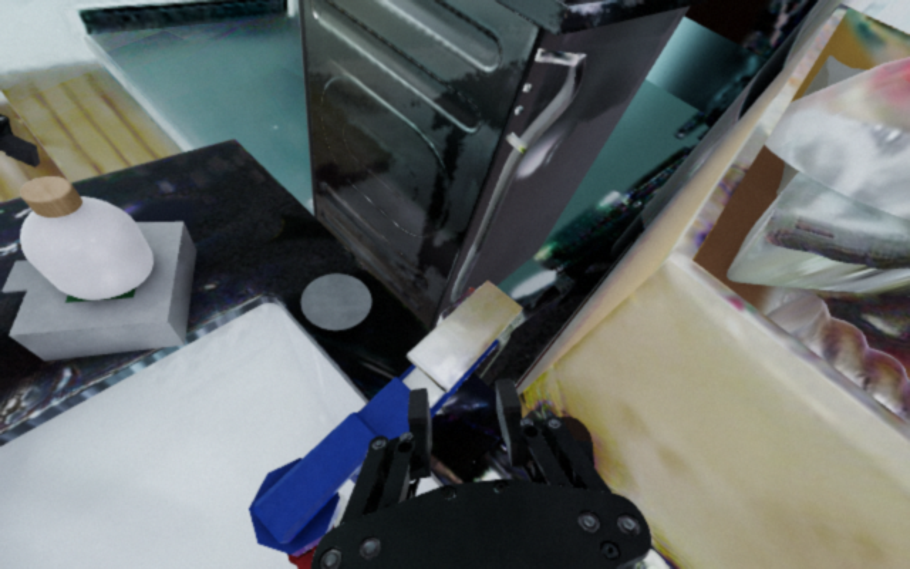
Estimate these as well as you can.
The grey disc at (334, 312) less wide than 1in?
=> no
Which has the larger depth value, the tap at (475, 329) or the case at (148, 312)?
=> case
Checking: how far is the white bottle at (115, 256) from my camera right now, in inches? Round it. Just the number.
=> 13
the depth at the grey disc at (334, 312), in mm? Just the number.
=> 414
